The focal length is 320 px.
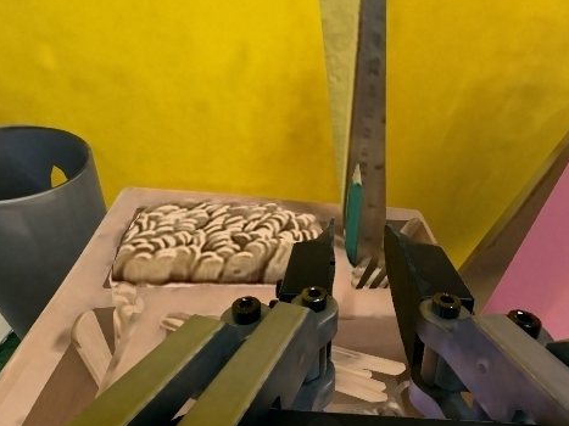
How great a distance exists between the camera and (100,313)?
0.140 meters

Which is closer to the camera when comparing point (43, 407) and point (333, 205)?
point (43, 407)

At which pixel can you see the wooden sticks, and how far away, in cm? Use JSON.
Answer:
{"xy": [349, 365], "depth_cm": 17.4}

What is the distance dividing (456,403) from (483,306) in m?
0.238

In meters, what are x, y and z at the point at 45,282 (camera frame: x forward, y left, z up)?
(0.169, 0.109, -0.033)

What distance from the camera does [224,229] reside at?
16.2 centimetres

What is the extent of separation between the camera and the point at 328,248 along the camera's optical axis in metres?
0.091

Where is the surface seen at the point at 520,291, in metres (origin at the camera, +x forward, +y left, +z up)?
(0.132, -0.110, -0.036)

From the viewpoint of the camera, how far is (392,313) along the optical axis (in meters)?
0.147

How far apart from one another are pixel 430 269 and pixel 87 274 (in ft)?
0.448

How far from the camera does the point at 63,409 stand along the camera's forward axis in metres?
0.130

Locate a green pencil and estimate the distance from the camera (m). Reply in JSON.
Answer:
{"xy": [353, 205], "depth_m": 0.150}

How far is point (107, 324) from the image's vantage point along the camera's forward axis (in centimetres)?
14.6

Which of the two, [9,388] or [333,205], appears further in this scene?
[333,205]

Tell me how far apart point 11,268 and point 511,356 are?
0.616ft

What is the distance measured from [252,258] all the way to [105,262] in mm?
63

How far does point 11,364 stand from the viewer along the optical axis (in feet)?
0.391

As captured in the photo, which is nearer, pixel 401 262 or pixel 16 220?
pixel 401 262

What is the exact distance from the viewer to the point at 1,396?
0.365 feet
